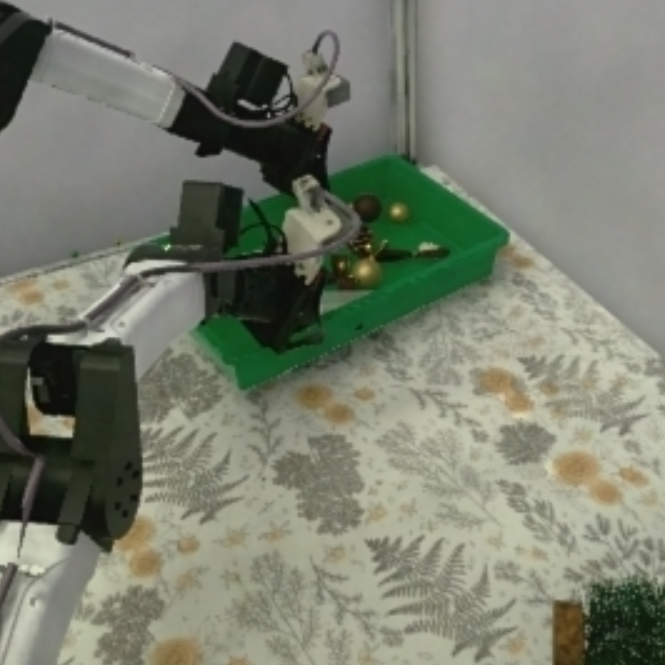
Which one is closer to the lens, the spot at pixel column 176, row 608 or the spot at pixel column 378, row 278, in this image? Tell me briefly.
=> The closer one is the spot at pixel column 176, row 608.
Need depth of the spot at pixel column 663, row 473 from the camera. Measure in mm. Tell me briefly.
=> It's 965 mm away.
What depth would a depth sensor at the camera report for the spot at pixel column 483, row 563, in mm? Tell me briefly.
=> Its depth is about 899 mm.
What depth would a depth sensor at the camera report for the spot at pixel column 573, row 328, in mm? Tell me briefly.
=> That's 1149 mm.
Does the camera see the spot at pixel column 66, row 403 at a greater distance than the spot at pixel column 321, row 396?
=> no
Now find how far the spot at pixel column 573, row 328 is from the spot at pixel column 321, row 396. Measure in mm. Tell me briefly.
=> The distance is about 306 mm.
